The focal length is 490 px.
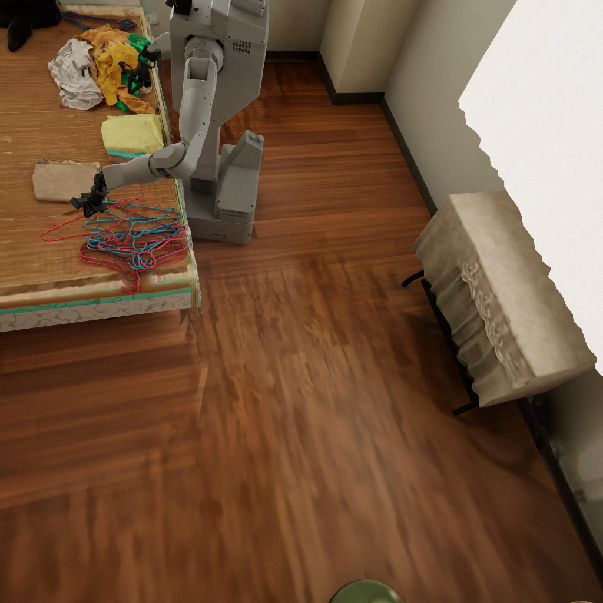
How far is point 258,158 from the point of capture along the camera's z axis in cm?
257.3

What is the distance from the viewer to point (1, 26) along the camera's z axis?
2745 mm

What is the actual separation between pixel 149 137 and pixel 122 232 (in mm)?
529

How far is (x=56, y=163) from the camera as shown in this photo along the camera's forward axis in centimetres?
234.4

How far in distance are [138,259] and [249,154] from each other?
2.728ft

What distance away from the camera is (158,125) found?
2.449 metres

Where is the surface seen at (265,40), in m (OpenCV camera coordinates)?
(-0.142, -1.025, 1.913)

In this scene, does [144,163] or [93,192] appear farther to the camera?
[93,192]

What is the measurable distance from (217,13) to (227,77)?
0.284 meters

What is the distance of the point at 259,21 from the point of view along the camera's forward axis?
1876mm

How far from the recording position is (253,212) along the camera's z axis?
269.0 cm

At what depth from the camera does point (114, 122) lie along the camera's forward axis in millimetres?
2471

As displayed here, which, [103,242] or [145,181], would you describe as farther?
[103,242]

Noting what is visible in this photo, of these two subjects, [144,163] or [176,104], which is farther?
[176,104]

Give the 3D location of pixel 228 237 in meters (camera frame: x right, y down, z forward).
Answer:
(-0.429, -0.377, 2.847)

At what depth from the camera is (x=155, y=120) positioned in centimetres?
245.1

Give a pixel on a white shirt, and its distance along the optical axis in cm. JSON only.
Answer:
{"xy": [78, 94], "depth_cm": 257.2}

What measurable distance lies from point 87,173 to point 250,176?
0.815m
